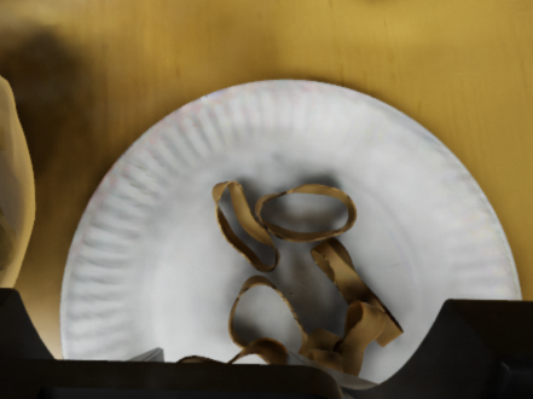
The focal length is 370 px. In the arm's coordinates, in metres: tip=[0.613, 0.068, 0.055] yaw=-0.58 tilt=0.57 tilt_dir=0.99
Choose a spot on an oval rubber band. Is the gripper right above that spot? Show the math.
Oval rubber band: at (284, 233)
Where the gripper would land: (221, 330)
Gap right in the picture ≈ 0.030 m
Gap up in the picture ≈ 0.049 m
Picture right, in the arm's axes = (cos(yaw), sin(yaw)) = (cos(-0.58), sin(-0.58)) = (0.836, -0.548)
Picture up, in the arm's axes = (-sin(yaw), cos(yaw)) = (0.548, 0.836)
Move = gap right × picture right + gap up × picture up = 0.030 × (0.836, -0.548) + 0.049 × (0.548, 0.836) = (0.052, 0.025) m
Target = tip + move = (0.613, 0.068) + (0.052, 0.025) = (0.665, 0.093) m
Distance to move = √(0.052² + 0.025²) = 0.058 m
Lined up (within 0.02 m)? 0.058 ≥ 0.02, so no
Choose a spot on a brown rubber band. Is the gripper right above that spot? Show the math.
Brown rubber band: at (258, 282)
Where the gripper would land: (221, 330)
Gap right in the picture ≈ 0.017 m
Gap up in the picture ≈ 0.025 m
Picture right, in the arm's axes = (cos(yaw), sin(yaw)) = (cos(-0.58), sin(-0.58)) = (0.836, -0.548)
Picture up, in the arm's axes = (-sin(yaw), cos(yaw)) = (0.548, 0.836)
Move = gap right × picture right + gap up × picture up = 0.017 × (0.836, -0.548) + 0.025 × (0.548, 0.836) = (0.028, 0.012) m
Target = tip + move = (0.613, 0.068) + (0.028, 0.012) = (0.641, 0.080) m
Distance to move = √(0.028² + 0.012²) = 0.030 m
Lined up (within 0.02 m)? 0.030 ≥ 0.02, so no
